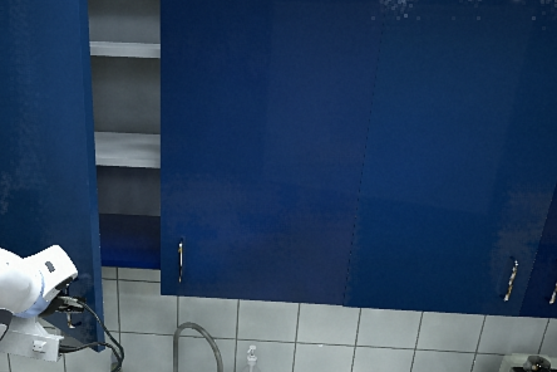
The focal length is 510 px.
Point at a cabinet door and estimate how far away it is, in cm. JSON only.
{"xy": [227, 152], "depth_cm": 115.6}
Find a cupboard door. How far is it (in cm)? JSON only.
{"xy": [434, 186], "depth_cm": 115.8}
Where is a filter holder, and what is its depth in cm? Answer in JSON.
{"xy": [535, 363], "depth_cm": 146.5}
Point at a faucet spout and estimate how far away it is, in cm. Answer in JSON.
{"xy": [192, 326], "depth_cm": 159.7}
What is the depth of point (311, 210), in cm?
119.5
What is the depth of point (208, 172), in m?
1.175
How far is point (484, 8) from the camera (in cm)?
102.3
